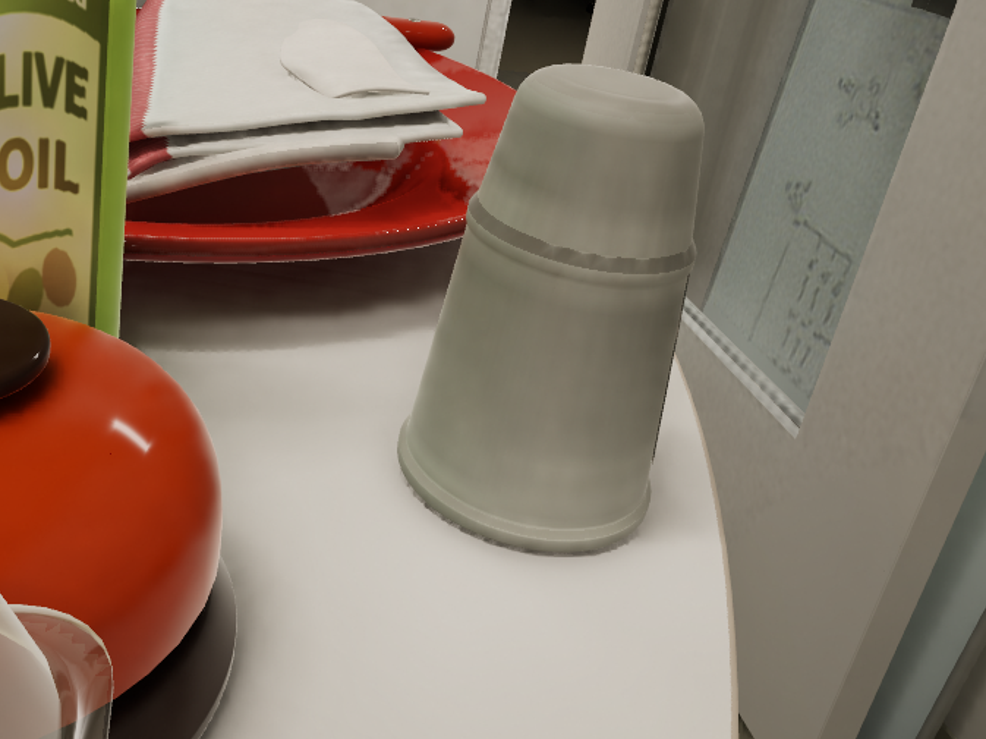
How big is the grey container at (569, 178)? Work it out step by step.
Actual span ≈ 7.6 cm
Opposite edges: (510, 545), (600, 66)
Span in pixels = √((600 − 510)² + (545 − 66)²) = 487 px
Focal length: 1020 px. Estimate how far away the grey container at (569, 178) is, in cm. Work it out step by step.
Depth = focal length × actual span / span in pixels = 1020 × 7.6 / 487 = 15.9 cm
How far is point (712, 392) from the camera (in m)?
1.199
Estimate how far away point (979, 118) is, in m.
0.842
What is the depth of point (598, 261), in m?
0.148
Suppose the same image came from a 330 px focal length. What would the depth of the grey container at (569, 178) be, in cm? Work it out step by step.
Depth = focal length × actual span / span in pixels = 330 × 7.6 / 487 = 5.1 cm
